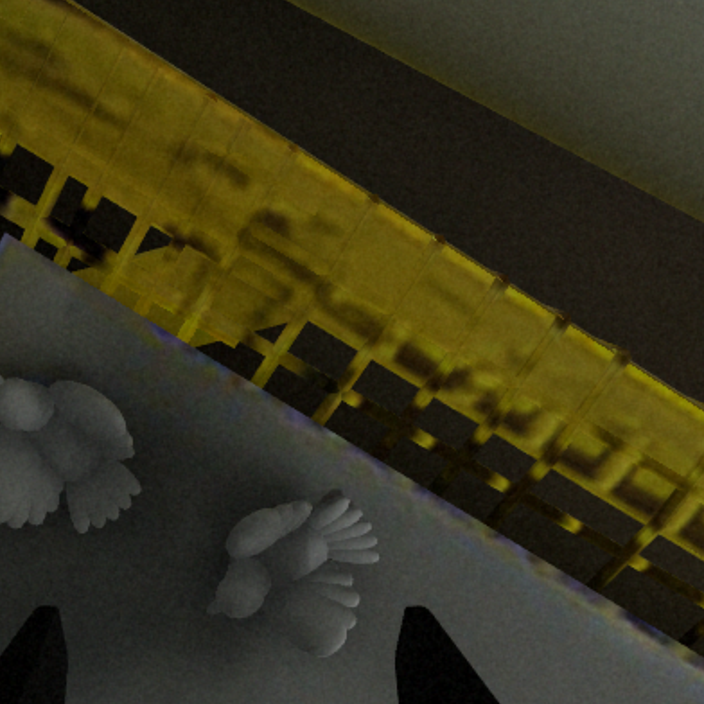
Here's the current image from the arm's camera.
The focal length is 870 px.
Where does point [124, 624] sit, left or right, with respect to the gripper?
Left
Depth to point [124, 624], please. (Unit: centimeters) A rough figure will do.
17 cm
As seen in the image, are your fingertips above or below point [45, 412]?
Below
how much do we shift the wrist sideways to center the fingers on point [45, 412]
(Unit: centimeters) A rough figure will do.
Left 3 cm
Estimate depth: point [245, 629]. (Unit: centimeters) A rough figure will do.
17 cm
